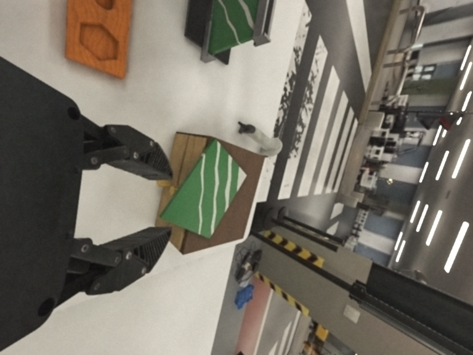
1. Is the barcode scanner located at the right of the gripper, in this picture? Answer yes or no.
Yes.
2. Break down the path from the hand to the green striped slab at column 216, row 181 into its three gripper-frame parts. Report lengths in meters. Digits only. Positive means right and up and forward.
(0.038, 0.039, 0.119)
3. Along the line the hand is pointing, how far ahead of the fingertips does the barcode scanner lie (meters)? Digits only.
0.286
4. To center the gripper on point column 211, row 206, go left or right?
right
5. Using the camera on my hand, how far up or down is the barcode scanner from where I point (meters)? Digits only. Count up as positive.
0.189
